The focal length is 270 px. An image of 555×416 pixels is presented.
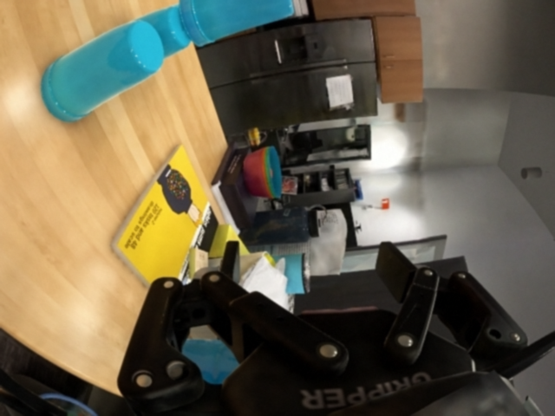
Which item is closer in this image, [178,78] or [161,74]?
[161,74]

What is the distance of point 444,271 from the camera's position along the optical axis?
1029 millimetres

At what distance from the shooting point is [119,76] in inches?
6.84

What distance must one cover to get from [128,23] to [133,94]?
0.586 ft

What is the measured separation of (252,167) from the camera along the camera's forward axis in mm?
581

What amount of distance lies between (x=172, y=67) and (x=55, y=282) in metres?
0.40

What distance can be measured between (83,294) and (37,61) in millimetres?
242

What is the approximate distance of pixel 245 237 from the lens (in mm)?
663

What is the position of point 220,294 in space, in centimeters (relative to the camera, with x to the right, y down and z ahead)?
(-2.1, 3.2, 9.6)

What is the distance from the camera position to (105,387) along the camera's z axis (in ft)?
0.67

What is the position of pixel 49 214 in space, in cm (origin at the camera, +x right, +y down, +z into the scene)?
(-21.3, 0.6, 18.7)

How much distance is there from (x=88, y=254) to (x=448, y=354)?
0.998 ft

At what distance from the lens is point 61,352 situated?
0.547ft

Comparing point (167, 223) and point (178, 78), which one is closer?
point (167, 223)

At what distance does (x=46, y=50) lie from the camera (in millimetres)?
165

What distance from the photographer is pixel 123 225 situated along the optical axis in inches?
11.21

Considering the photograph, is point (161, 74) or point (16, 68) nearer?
point (16, 68)
